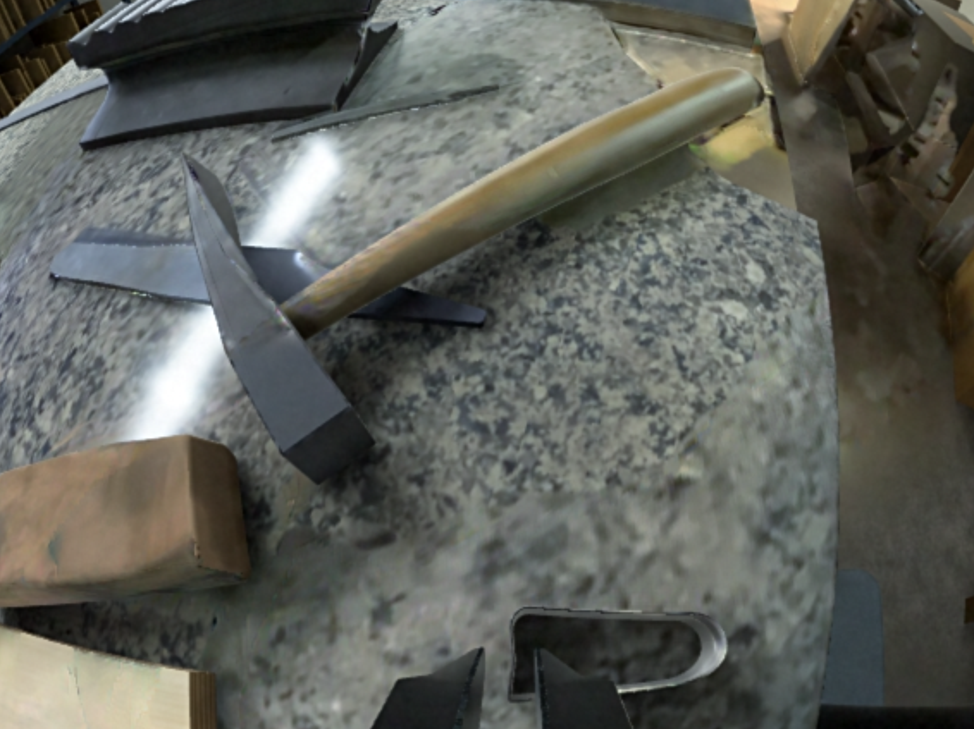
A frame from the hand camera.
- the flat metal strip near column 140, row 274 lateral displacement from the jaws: 17.5 centimeters left
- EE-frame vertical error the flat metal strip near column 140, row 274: 12.2 centimeters up
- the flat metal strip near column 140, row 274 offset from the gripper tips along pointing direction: 7.0 centimeters
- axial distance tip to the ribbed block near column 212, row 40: 10.9 centimeters
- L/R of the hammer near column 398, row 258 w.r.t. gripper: left
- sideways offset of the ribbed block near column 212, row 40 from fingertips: 20.2 centimeters left
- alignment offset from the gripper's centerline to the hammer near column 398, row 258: 3.9 centimeters left, then 11.3 centimeters up
